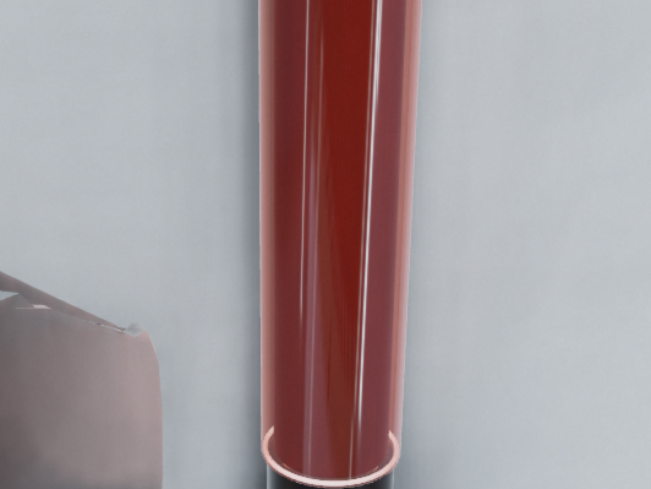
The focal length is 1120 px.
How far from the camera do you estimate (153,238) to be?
118mm

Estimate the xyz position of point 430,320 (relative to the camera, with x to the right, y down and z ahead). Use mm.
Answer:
(12, 8, 125)

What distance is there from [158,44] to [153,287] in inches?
1.04

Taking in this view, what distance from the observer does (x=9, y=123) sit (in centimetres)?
11.2

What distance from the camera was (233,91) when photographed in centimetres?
11.3

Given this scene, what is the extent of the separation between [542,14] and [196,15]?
3.5cm

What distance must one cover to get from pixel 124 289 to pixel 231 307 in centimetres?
1.2

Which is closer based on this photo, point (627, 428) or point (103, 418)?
point (103, 418)

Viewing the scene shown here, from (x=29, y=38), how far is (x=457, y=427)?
6.4 cm

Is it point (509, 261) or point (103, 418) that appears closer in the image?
point (103, 418)

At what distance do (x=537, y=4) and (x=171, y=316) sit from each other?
0.050 m

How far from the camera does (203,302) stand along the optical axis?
4.78 inches

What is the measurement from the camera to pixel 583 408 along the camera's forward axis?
131mm

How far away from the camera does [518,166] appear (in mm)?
120

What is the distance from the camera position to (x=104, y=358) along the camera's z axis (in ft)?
0.180

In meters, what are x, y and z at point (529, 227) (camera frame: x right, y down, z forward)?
(0.022, -0.002, 0.122)

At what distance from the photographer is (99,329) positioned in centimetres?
5.4

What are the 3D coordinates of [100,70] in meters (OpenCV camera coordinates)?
(-0.023, -0.017, 0.111)

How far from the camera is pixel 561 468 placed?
0.440 ft
